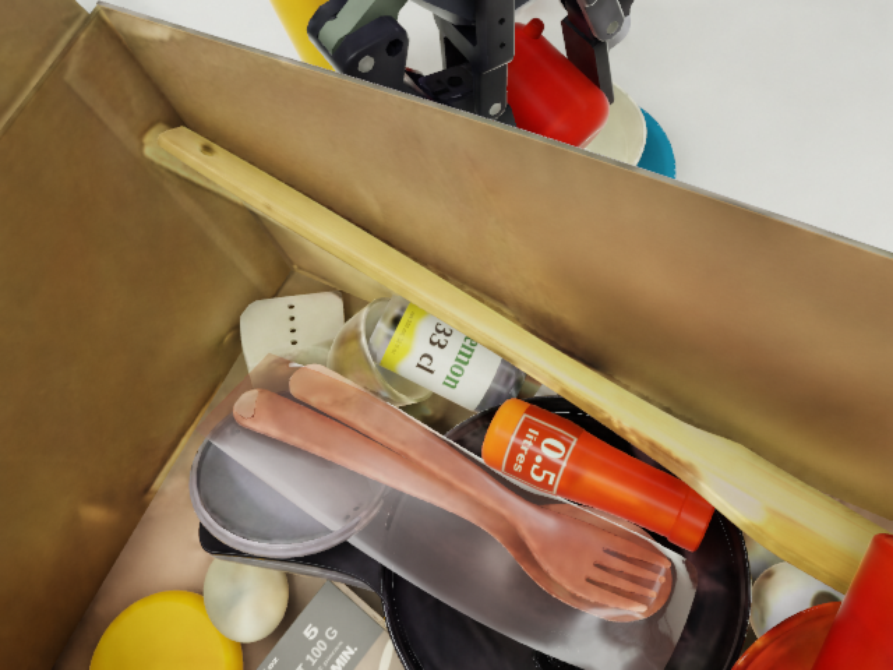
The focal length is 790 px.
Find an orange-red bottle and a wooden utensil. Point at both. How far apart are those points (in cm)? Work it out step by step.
Orange-red bottle: at (603, 486), depth ≈ 25.3 cm
Wooden utensil: at (833, 556), depth ≈ 24.2 cm
Offset across the image ≈ 7.1 cm
Depth offset = 25.3 - 24.2 = 1.1 cm
Total distance = √(offset across the image² + depth offset²) = √(7.1² + 1.1²) = 7.2 cm
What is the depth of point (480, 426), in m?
0.290
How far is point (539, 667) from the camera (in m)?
0.250
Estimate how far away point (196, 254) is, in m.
0.287
